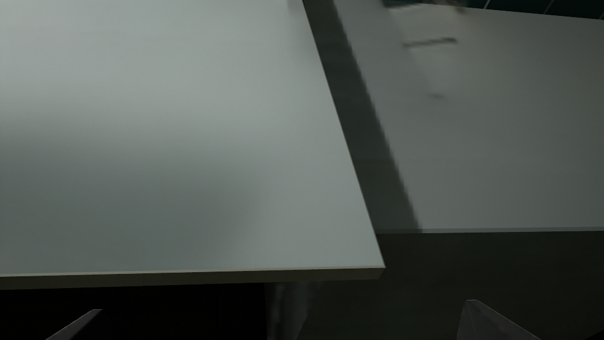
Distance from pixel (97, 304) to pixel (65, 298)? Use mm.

67 millimetres

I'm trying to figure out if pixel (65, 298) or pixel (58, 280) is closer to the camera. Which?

Pixel (58, 280)

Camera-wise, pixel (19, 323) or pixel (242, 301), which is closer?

Pixel (242, 301)

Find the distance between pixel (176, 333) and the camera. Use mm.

950 millimetres

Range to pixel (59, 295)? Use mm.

960 millimetres

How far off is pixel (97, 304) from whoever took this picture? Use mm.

961 millimetres

